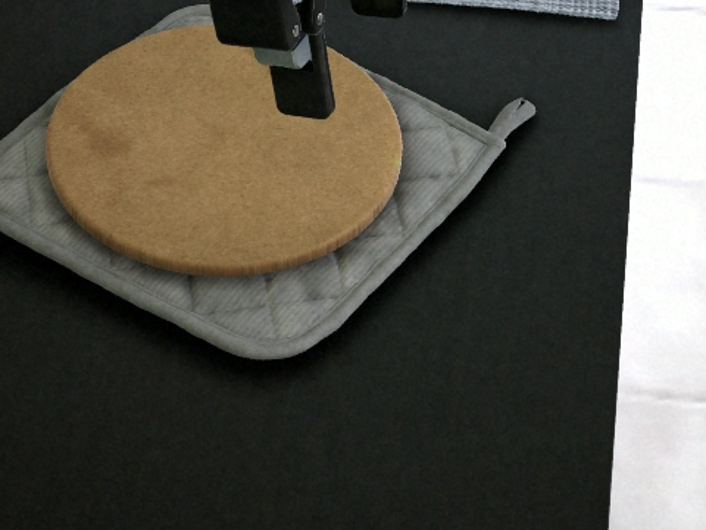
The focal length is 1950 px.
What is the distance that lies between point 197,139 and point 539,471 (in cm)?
25.9

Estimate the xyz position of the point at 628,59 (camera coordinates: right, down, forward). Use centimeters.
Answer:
(15.5, -11.5, 109.5)

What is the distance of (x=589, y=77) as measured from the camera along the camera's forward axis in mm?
1084

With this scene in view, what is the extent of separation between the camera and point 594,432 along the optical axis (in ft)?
2.969

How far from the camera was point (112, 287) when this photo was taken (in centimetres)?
95.0

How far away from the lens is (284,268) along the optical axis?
959 mm

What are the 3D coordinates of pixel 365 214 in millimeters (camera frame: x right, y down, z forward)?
(6, -25, 977)

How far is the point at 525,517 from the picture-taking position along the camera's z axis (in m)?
0.870

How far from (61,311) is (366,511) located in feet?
0.631

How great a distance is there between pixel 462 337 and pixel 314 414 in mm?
86

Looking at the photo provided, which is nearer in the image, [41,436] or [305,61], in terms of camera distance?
[305,61]

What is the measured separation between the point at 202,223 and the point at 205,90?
98 mm

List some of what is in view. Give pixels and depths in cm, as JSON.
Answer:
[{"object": "grey pot holder", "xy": [434, 147], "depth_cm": 102.4}, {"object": "round wooden board", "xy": [225, 156], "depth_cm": 100.1}]

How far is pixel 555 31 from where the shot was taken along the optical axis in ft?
3.649

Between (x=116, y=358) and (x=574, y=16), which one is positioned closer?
(x=116, y=358)

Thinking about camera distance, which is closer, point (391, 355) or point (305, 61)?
point (305, 61)

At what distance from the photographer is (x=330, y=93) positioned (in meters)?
0.709

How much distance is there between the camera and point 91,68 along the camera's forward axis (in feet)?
3.423
